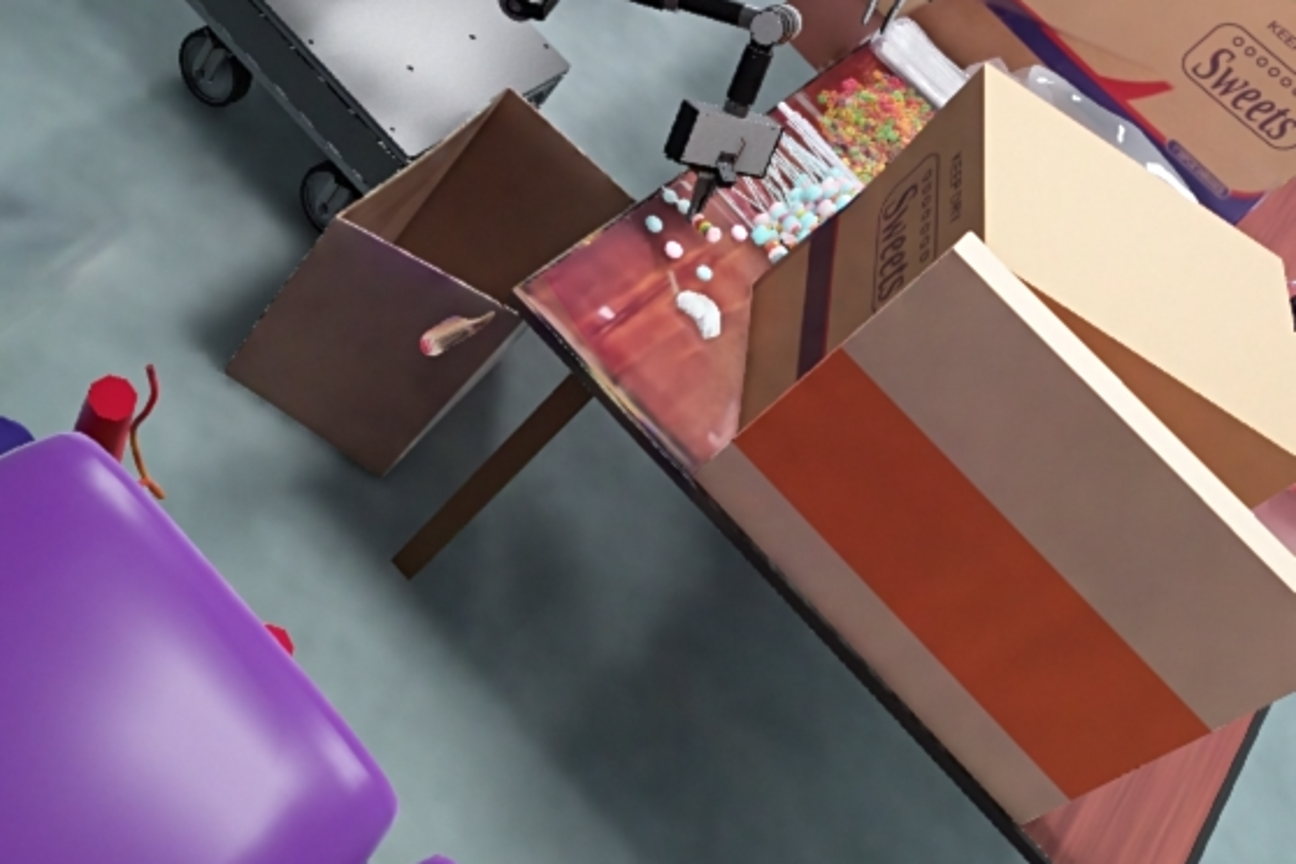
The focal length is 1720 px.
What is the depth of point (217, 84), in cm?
320.2
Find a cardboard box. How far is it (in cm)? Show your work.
Location: (1037, 488)
Edge pixels: (836, 348), (1200, 738)
Size in pixels = √((1200 - 836)² + (738 - 348)²) = 533 px
Actual size ≈ 62.1 cm
Distance = focal length × actual size / size in pixels = 1720 × 62.1 / 533 = 200.4 cm
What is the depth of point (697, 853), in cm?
280.3
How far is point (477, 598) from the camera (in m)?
2.894
